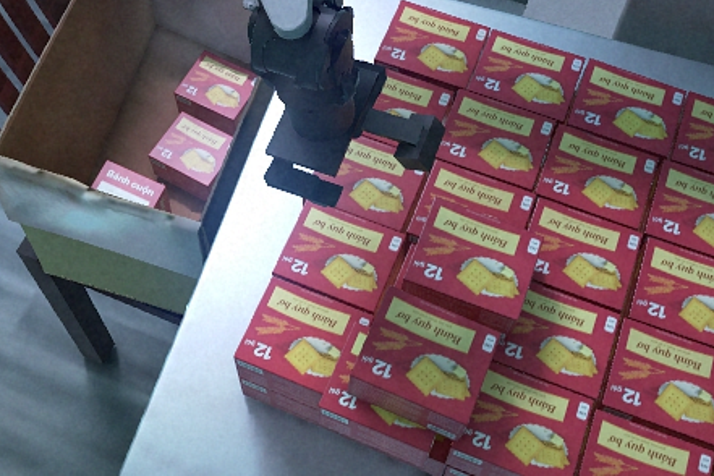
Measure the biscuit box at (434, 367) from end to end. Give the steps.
True span ≈ 10.9 cm
Endpoints: (365, 338), (480, 387)
Span in pixels = √((480 − 365)² + (387 − 338)²) = 125 px
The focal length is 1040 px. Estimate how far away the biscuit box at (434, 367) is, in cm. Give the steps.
Depth = focal length × true span / span in pixels = 1040 × 10.9 / 125 = 90.7 cm
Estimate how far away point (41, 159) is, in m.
1.400
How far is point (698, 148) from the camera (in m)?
1.090
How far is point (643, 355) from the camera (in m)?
0.979
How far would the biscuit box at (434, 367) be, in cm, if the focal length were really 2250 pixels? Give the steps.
Depth = focal length × true span / span in pixels = 2250 × 10.9 / 125 = 196.2 cm
